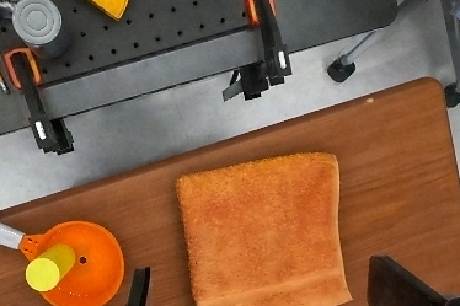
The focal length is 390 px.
Query: Can you tell me the distance from the gripper's fingers to the orange folded towel @ (262, 245)?
Result: 0.241 m.
Query: Can you tell me the distance from the gripper's fingers to the yellow block @ (43, 266)?
Result: 0.227 m.
Query: Can you tell me the distance from the gripper's fingers to the orange toy frying pan @ (101, 274)?
Result: 0.262 m.
Query: Can you tell me the distance from the gripper's fingers to the point at (258, 286)?
Result: 0.256 m.
Query: Can you tell me the distance from the gripper's fingers to the point at (434, 133)?
Result: 0.396 m.
